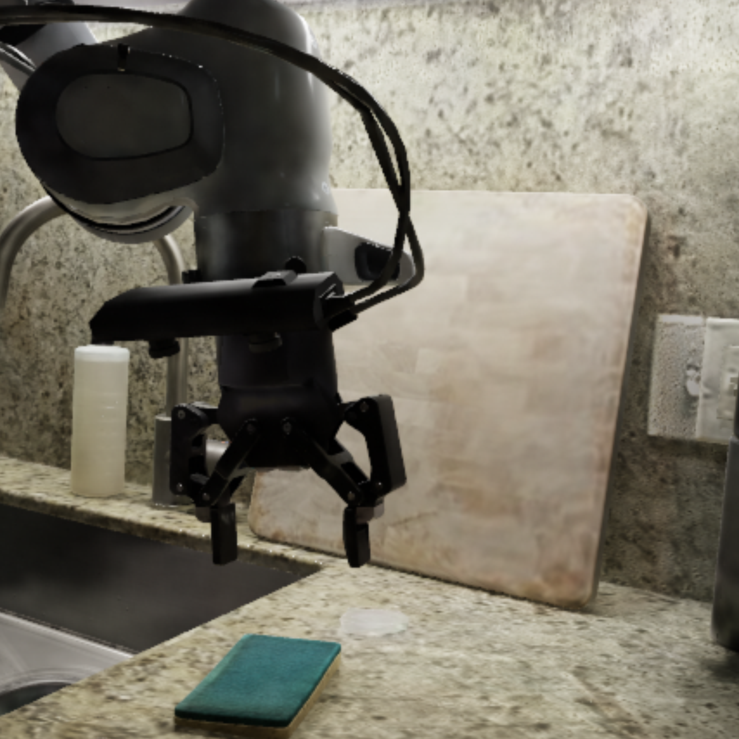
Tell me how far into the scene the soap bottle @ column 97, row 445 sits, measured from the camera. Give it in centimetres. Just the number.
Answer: 109.3
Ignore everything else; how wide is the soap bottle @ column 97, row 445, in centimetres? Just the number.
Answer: 6.0
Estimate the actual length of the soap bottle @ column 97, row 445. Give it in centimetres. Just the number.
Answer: 17.8
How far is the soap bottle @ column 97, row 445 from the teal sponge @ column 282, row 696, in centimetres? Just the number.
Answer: 60.1
